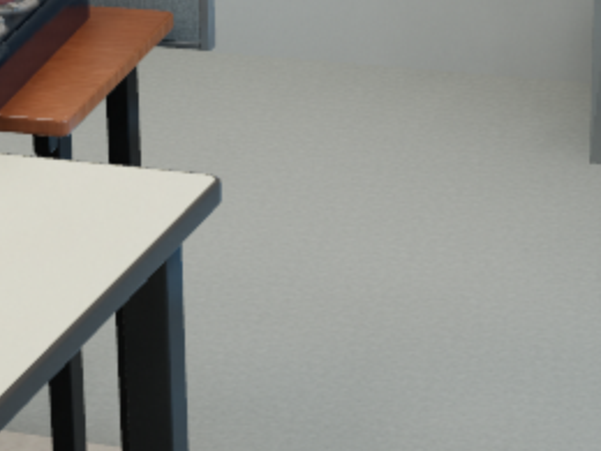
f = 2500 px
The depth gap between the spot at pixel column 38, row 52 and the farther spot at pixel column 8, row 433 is 75 centimeters.
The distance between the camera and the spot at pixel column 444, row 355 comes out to 389 centimeters.
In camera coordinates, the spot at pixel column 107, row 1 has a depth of 316 centimeters.
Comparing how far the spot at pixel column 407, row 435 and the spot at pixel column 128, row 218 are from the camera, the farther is the spot at pixel column 407, row 435.
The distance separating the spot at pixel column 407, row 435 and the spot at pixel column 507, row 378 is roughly 25 centimeters.
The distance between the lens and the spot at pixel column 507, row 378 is 381 centimeters.
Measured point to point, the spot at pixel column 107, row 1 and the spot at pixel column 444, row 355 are 99 centimeters apart.
